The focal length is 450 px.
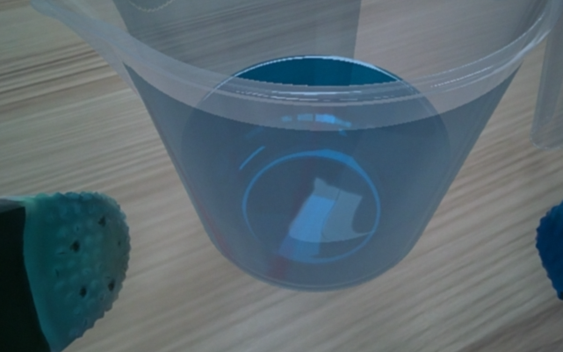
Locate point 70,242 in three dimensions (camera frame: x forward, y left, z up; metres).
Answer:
(0.085, 0.039, -0.012)

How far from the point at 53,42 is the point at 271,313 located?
178 mm

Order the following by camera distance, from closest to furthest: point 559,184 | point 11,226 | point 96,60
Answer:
point 11,226 → point 559,184 → point 96,60

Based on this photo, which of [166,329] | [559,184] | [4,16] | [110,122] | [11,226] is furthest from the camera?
[4,16]

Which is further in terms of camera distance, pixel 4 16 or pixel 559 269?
pixel 4 16

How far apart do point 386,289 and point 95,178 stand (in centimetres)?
11.1

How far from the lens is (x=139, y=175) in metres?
0.17

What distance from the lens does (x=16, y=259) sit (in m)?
0.08

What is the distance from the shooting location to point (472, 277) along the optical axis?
0.14 meters

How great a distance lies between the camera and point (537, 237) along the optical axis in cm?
10.0

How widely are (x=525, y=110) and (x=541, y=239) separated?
0.11m

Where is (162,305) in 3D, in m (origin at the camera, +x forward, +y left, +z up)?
(0.135, 0.035, -0.039)

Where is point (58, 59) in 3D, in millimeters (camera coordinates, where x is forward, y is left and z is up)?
(215, 105, 55)

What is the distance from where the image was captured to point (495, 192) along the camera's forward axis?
15.8cm

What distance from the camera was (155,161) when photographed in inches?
6.78

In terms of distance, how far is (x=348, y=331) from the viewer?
12.9 cm

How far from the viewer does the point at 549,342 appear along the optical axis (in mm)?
125

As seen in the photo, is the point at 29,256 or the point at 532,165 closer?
the point at 29,256

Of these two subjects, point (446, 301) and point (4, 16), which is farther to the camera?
point (4, 16)

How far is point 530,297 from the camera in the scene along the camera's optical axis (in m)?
0.13

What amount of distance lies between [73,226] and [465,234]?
0.389 feet

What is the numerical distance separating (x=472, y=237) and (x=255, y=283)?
0.07m

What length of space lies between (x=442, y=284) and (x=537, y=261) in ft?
0.11
